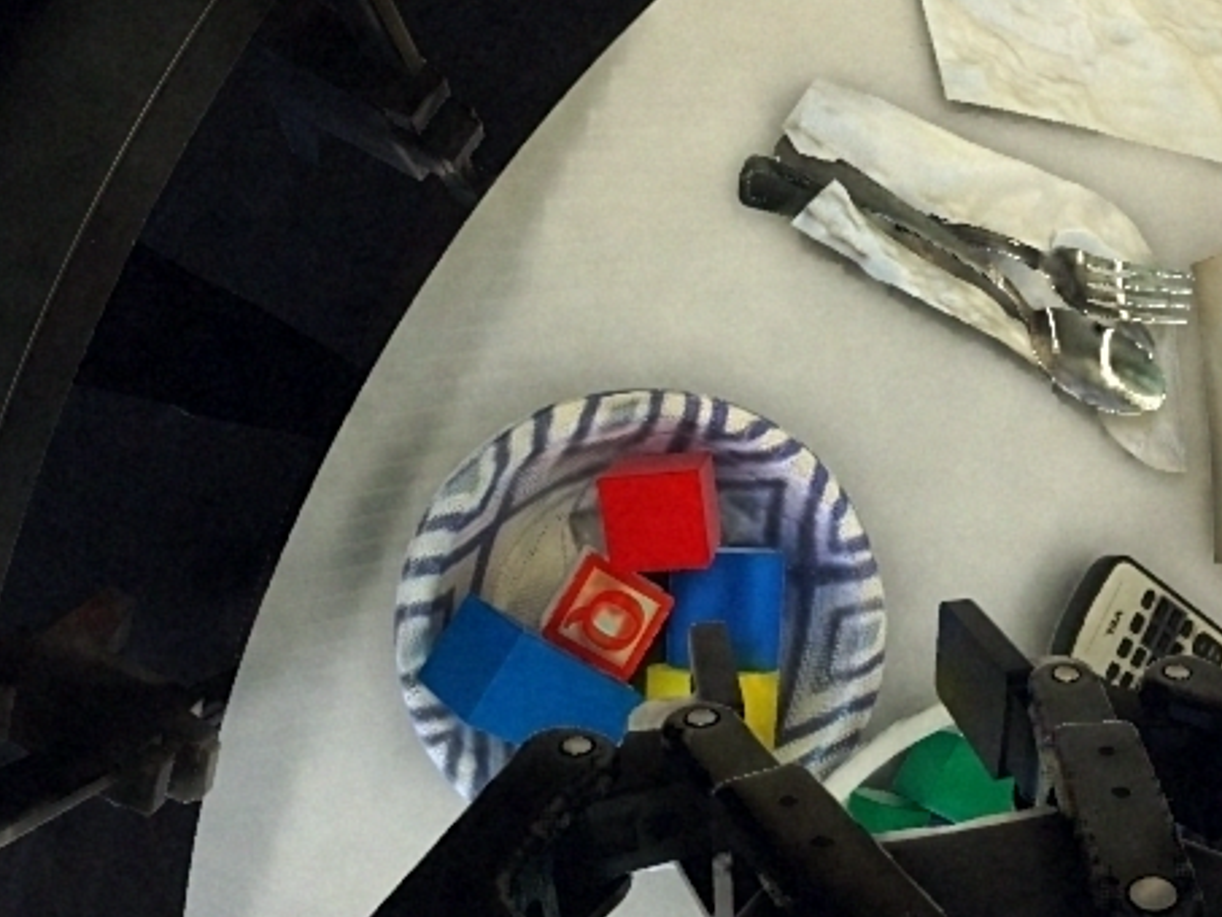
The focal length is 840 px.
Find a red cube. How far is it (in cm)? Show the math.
Location: (675, 511)
Edge pixels: (601, 519), (717, 507)
Apparent size = √((717 − 601)² + (519 − 507)²) = 117 px
Physical size ≈ 3.5 cm
Depth = focal length × physical size ÷ apparent size = 840 × 3.5 ÷ 117 = 25.1 cm
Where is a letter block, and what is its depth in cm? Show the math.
Location: (611, 610)
Edge pixels: (558, 585), (651, 641)
Apparent size = √((651 − 558)² + (641 − 585)²) = 109 px
Physical size ≈ 3.4 cm
Depth = focal length × physical size ÷ apparent size = 840 × 3.4 ÷ 109 = 26.2 cm
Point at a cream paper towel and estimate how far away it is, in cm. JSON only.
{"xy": [1101, 17], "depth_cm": 32.1}
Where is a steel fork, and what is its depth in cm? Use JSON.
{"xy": [1074, 279], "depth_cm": 30.5}
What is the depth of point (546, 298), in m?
0.283
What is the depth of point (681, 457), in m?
0.255
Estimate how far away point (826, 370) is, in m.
0.293
